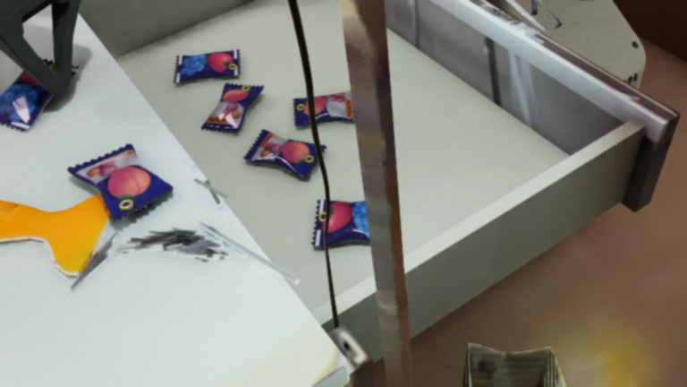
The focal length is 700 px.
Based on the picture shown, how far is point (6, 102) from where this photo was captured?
0.46 metres

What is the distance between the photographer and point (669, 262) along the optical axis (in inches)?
48.68

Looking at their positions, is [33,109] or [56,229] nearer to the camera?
[56,229]

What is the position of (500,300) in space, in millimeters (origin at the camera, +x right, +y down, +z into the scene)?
(271, 184, 1213)

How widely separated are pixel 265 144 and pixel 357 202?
0.317 feet

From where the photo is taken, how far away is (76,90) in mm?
478

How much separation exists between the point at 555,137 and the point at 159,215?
0.30 metres

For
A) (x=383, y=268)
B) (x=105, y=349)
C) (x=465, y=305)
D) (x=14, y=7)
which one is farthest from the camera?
(x=465, y=305)

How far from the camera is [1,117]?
46.0cm

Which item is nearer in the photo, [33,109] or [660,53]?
[33,109]

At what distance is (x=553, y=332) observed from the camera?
116.1 centimetres

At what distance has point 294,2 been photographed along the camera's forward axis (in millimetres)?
196

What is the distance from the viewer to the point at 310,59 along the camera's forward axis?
635 mm

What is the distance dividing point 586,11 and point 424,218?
0.71 metres

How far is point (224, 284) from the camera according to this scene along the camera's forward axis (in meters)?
0.35

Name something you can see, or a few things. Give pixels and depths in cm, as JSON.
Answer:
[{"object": "candy packet", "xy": [224, 68], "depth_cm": 62.1}, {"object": "blue packet", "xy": [116, 188], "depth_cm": 38.9}, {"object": "orange scraper", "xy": [80, 231], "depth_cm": 38.4}]

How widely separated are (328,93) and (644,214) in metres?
0.93

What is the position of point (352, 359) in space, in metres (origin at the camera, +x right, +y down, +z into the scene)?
(0.005, 0.080, 0.339)
